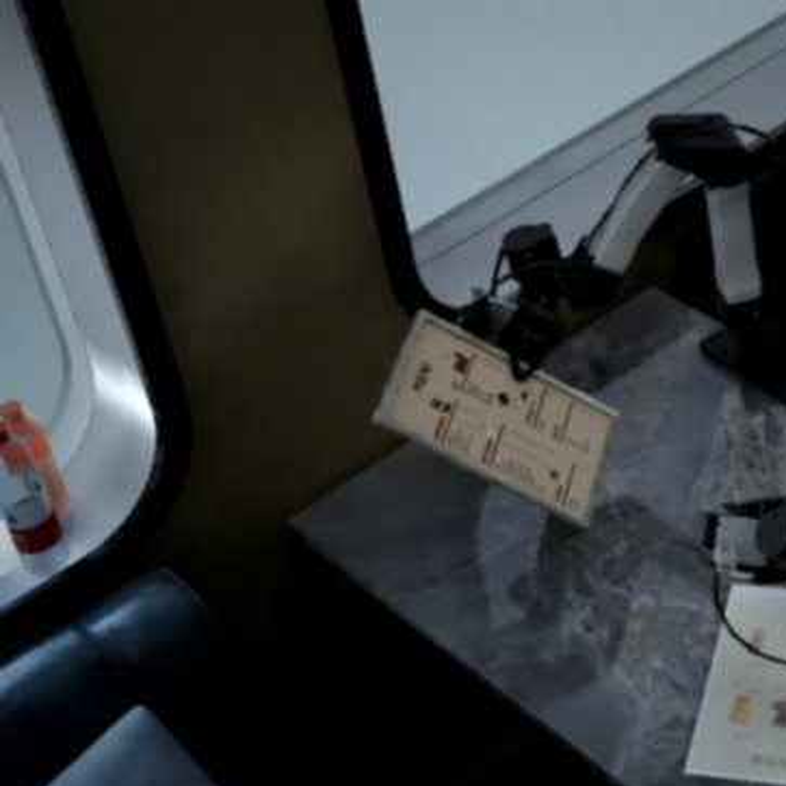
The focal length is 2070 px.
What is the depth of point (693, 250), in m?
3.166
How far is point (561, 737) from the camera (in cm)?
251.3
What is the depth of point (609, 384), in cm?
302.2
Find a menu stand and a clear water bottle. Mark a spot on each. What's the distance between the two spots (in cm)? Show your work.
Menu stand: pixel (464, 382), depth: about 266.2 cm
Clear water bottle: pixel (24, 518), depth: about 260.7 cm
Offset in the image plane: about 57.7 cm
Depth offset = 266.2 - 260.7 = 5.5 cm
Distance = sqrt(offset in the image plane^2 + depth offset^2) = sqrt(57.7^2 + 5.5^2) = 58.0 cm
